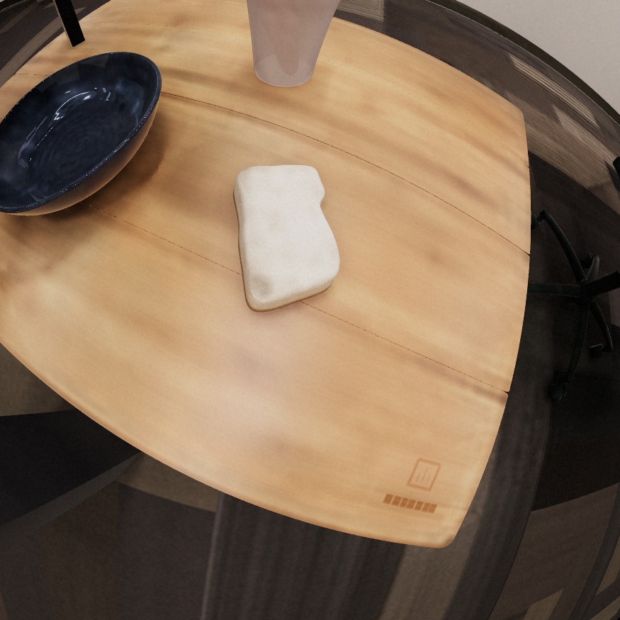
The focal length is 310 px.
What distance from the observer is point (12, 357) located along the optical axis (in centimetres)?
59.4

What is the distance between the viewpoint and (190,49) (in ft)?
0.911

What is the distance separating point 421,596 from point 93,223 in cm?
115.2

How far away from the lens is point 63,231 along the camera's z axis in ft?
0.686

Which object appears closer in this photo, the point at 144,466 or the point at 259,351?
the point at 259,351

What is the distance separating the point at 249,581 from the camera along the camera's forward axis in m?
0.581

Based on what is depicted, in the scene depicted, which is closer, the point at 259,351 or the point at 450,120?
the point at 259,351

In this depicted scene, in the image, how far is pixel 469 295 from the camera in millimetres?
253

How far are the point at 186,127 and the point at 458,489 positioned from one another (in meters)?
0.411

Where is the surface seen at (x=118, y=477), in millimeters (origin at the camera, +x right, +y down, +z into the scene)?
(-466, 422, 593)

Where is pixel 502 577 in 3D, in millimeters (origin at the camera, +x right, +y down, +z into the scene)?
(673, 944, 656)

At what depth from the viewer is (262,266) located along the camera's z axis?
0.668 ft

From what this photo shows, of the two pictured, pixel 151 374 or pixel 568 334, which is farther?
pixel 568 334

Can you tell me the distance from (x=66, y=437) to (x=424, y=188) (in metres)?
0.630

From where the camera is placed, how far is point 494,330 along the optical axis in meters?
0.250

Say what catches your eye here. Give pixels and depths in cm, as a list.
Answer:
- translucent cup (281, 51): 22.6 cm
- dark blue dish (78, 143): 21.8 cm
- white block (279, 256): 20.7 cm

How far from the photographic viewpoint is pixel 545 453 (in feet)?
2.540

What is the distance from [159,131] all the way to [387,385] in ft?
1.008
